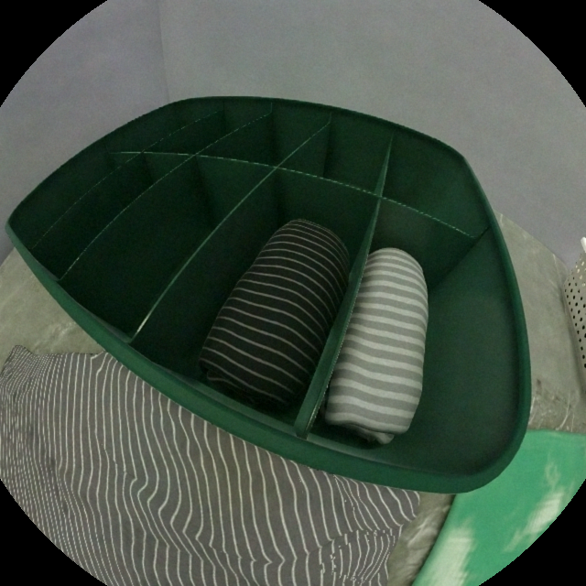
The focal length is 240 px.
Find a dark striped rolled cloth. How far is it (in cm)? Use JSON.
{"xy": [256, 363], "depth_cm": 8.8}
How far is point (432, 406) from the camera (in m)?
0.092
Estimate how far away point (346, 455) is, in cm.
3.7
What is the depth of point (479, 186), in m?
0.106
